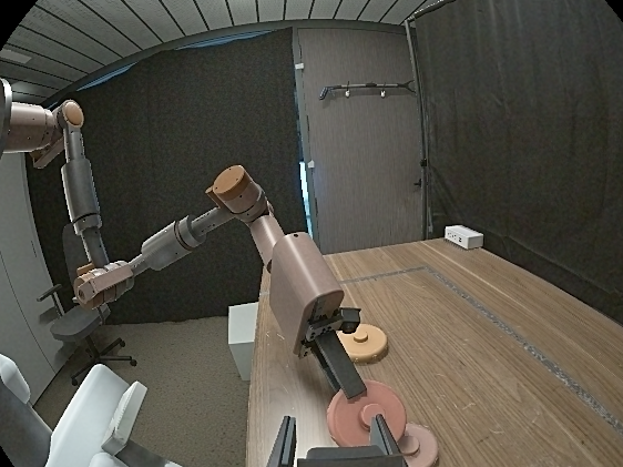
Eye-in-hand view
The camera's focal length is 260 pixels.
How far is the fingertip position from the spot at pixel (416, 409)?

213 mm.

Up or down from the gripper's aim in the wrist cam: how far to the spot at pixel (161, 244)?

Up by 127 mm.

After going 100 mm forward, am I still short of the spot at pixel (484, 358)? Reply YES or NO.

YES.

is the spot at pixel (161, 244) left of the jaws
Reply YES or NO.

YES.

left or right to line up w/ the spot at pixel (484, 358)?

Right.

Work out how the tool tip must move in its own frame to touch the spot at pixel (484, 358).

Right by 258 mm, down by 60 mm, forward by 205 mm.

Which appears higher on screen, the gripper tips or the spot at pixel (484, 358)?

The spot at pixel (484, 358).

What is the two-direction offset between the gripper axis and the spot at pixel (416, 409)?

Right by 118 mm, down by 95 mm.

